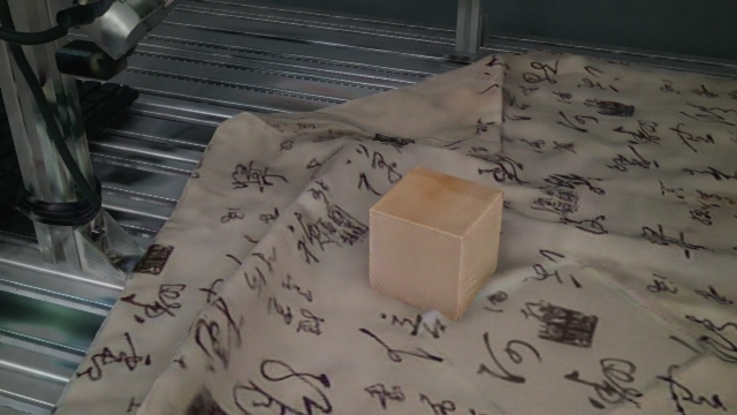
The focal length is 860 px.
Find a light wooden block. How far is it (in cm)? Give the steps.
Pixel: (416, 228)
Edge pixels: (414, 306), (450, 175)
Span in pixels = √((450 − 414)² + (306 − 175)²) = 136 px
Actual span ≈ 8.2 cm
Depth = focal length × actual span ÷ span in pixels = 860 × 8.2 ÷ 136 = 51.9 cm
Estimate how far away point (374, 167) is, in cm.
61.3
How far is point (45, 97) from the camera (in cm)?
47.8
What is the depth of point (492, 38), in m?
0.901
